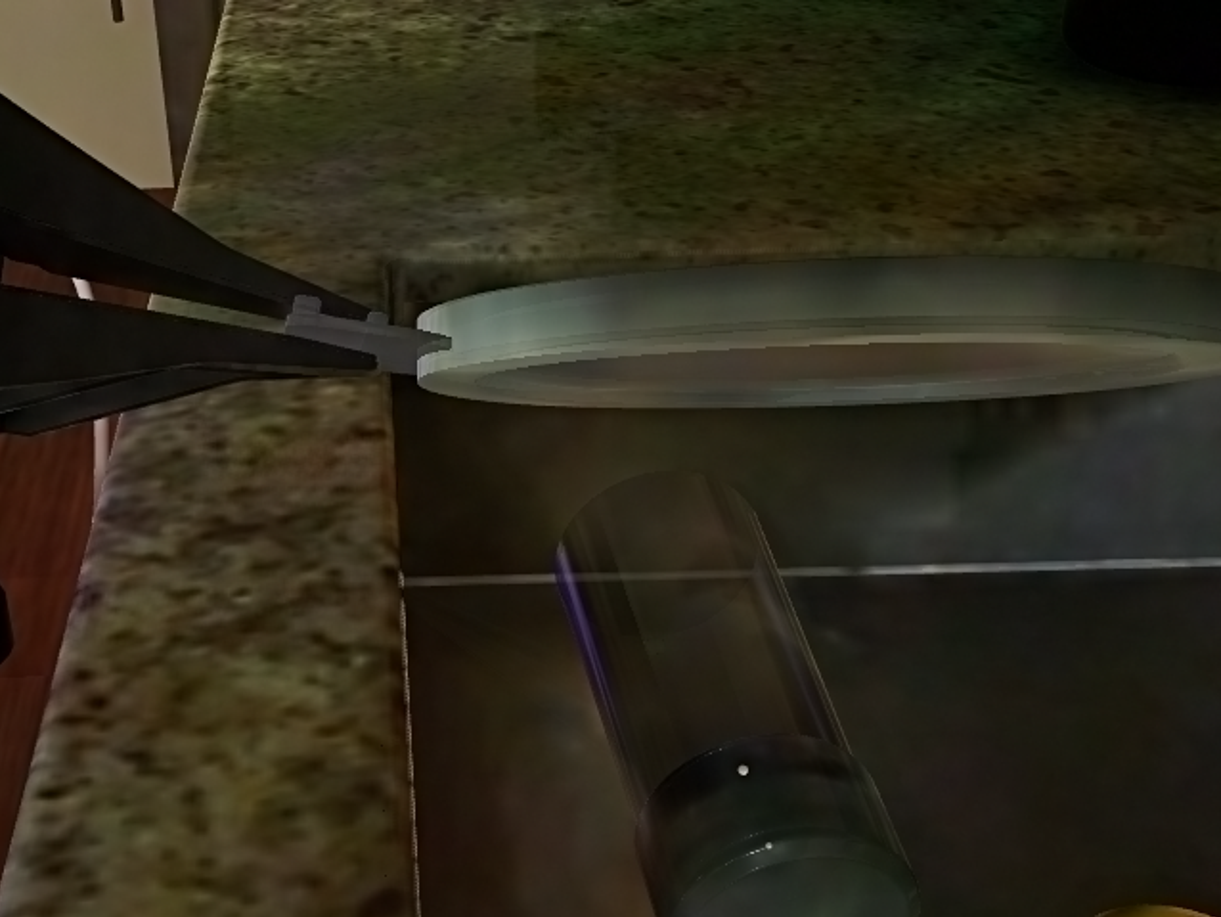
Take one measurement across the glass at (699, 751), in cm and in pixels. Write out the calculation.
True size ≈ 7.2 cm
Edge pixels: (622, 785), (828, 696)
Size in the image = √((828 - 622)² + (785 - 696)²) = 224 px
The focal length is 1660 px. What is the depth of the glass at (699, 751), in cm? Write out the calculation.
Distance from the camera = focal length · true size / size in the image = 1660 · 7.2 / 224 = 53.4 cm
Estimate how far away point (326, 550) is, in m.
0.456
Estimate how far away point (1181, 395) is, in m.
0.663
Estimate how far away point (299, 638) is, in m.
0.424
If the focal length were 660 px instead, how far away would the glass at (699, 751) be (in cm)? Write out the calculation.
Distance from the camera = focal length · true size / size in the image = 660 · 7.2 / 224 = 21.2 cm
